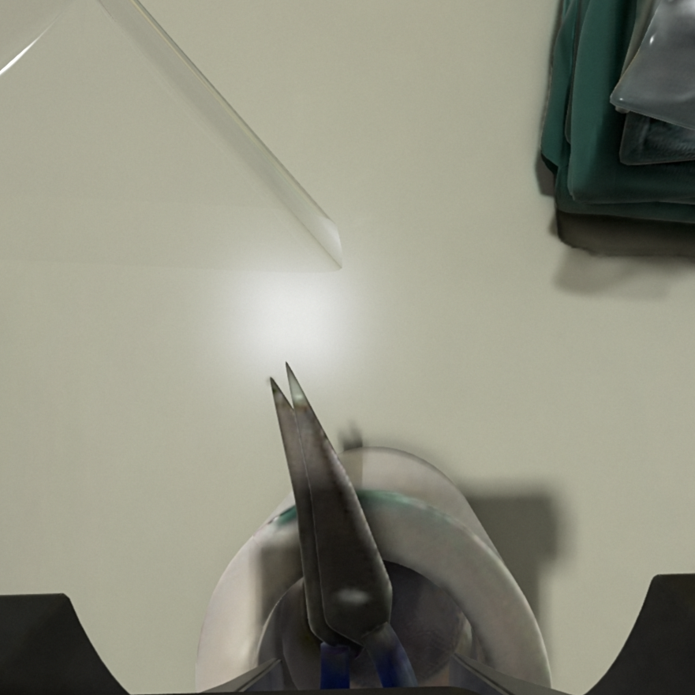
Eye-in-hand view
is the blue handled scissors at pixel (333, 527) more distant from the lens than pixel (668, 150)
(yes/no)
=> no
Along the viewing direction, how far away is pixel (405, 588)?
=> 16.6 centimeters
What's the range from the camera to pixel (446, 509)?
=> 15.5 centimeters
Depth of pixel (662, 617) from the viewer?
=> 4.3 centimeters
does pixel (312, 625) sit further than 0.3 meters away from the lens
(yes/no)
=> no
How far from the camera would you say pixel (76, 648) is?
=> 4.7 centimeters
